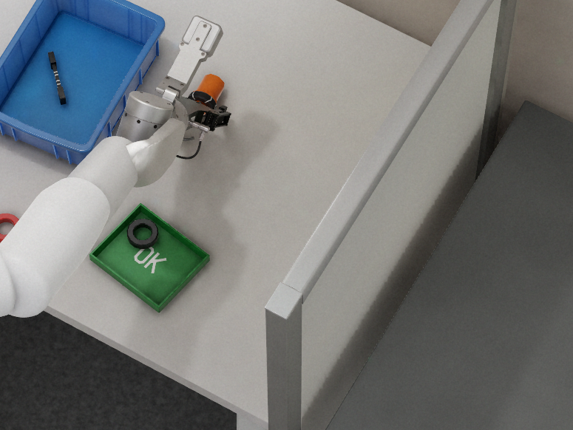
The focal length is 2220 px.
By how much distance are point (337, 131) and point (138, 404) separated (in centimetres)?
80.4

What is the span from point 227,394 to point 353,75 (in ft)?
1.705

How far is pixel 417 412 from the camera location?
2890 millimetres

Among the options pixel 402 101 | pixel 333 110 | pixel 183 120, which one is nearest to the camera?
pixel 402 101

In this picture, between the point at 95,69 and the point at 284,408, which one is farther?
the point at 95,69

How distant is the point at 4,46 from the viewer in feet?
10.304

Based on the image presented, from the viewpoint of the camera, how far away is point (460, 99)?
293.6cm

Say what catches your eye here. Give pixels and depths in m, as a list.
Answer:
- tray (177, 261): 2.982 m

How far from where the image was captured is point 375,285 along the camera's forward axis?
2.980m

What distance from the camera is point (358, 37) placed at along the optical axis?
3.163 meters

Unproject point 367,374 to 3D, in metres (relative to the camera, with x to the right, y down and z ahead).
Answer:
(0.107, 0.211, 2.914)

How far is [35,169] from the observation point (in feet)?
10.000

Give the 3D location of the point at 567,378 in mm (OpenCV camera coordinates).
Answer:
(371, 216, 2918)

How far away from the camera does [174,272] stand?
2.974 meters

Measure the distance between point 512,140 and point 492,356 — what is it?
1.098 feet

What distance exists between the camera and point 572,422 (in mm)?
2889

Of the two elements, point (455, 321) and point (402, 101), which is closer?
point (402, 101)

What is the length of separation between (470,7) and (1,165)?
708 millimetres
